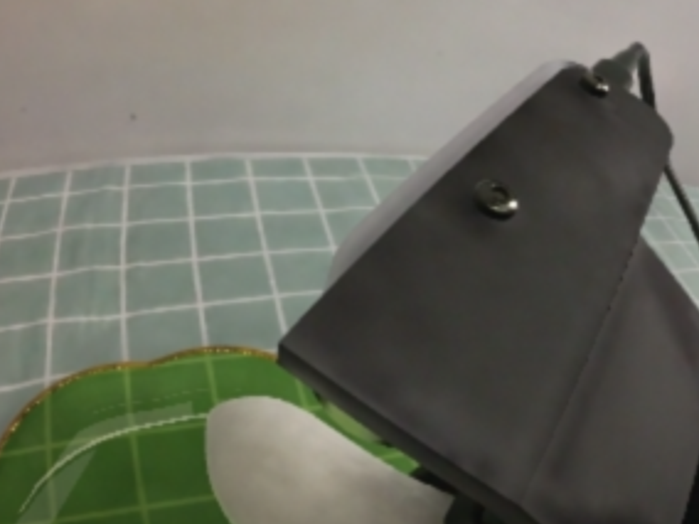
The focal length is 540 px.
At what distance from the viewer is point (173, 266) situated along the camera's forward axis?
13.19 inches

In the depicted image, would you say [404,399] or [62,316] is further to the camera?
[62,316]

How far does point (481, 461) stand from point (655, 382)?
27mm

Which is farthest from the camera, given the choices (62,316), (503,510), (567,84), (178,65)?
(178,65)

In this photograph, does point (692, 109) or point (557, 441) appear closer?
point (557, 441)

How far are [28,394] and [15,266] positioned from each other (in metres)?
0.097

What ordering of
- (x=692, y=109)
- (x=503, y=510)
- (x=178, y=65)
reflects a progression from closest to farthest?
(x=503, y=510) < (x=178, y=65) < (x=692, y=109)

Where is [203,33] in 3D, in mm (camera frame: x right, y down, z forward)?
(-110, -165, 361)

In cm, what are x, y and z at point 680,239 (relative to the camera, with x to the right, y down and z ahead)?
(35.2, -3.4, 50.3)

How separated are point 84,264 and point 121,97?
5.35 inches

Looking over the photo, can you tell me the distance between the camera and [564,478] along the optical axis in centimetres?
4.3

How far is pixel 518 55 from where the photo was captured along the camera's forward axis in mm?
435

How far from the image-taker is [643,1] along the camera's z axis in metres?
0.405

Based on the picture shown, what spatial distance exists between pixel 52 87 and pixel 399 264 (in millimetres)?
398

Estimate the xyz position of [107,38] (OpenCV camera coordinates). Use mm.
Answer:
(-176, -161, 340)

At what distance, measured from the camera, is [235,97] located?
0.408 meters

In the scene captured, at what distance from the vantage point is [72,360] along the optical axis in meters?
0.274

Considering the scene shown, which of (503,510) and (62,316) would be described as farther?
(62,316)

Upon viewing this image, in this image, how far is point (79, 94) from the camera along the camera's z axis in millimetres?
364

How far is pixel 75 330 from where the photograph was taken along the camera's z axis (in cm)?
28.7

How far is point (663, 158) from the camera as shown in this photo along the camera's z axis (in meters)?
0.079

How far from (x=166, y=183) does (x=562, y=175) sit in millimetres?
364

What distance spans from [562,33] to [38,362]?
1.526 feet
